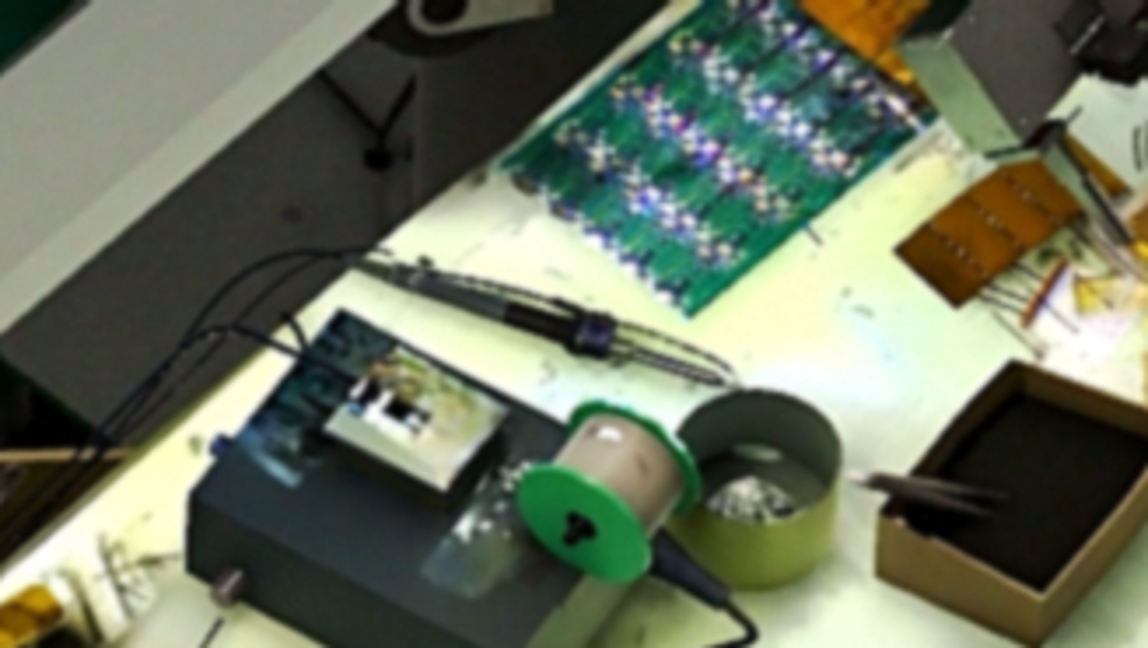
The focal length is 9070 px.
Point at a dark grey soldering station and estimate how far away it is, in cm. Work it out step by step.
Pixel: (397, 520)
Edges: (236, 434), (601, 623)
Span in pixels = √((601 - 236)² + (623 - 434)²) = 411 px
Physical span ≈ 20.8 cm
Depth = focal length × physical span / span in pixels = 9070 × 20.8 / 411 = 459.0 cm
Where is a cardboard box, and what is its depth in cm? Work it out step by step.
Pixel: (1076, 495)
Edges: (938, 607), (1114, 392)
Span in pixels = √((1114 - 938)² + (607 - 392)²) = 278 px
Physical span ≈ 14.5 cm
Depth = focal length × physical span / span in pixels = 9070 × 14.5 / 278 = 473.1 cm
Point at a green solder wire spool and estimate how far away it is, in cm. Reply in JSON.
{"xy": [593, 467], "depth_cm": 448.8}
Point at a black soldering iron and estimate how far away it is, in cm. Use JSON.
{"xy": [586, 327], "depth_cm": 468.7}
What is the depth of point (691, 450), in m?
4.645
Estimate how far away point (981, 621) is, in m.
4.606
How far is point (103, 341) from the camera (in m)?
5.207
